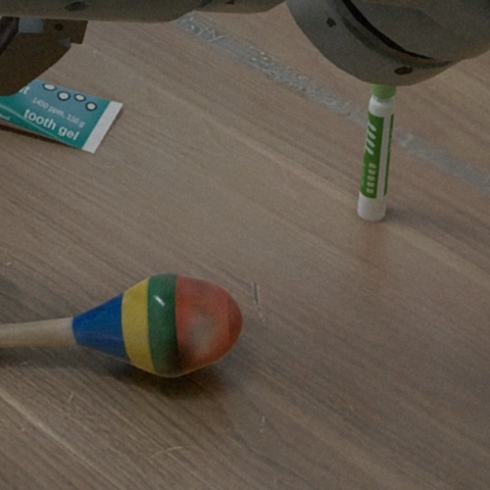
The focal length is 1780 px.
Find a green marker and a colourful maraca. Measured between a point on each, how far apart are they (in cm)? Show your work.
Green marker: at (373, 178), depth ≈ 114.8 cm
Colourful maraca: at (172, 327), depth ≈ 100.5 cm
Difference in the image plane ≈ 14.8 cm
Depth difference = 114.8 - 100.5 = 14.3 cm
Straight-line distance = √(difference in the image plane² + depth difference²) = √(14.8² + 14.3²) = 20.6 cm
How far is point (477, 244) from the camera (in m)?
1.157
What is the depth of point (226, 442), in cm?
100.5
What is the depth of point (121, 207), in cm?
116.6
